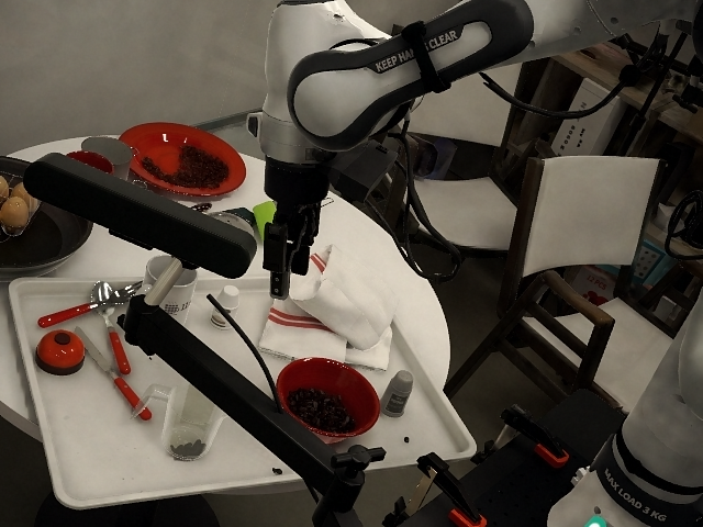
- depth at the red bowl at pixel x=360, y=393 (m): 1.56
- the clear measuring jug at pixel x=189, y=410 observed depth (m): 1.43
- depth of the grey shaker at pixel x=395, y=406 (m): 1.59
